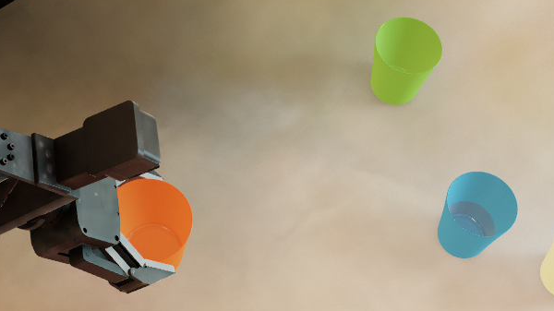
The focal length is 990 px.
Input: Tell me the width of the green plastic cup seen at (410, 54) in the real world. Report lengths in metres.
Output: 0.076 metres
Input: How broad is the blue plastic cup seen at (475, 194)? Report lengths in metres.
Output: 0.078 metres
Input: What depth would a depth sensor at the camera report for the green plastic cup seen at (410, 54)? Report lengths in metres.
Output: 1.188 metres
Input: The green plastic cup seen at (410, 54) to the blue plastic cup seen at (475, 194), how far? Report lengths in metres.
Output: 0.202 metres
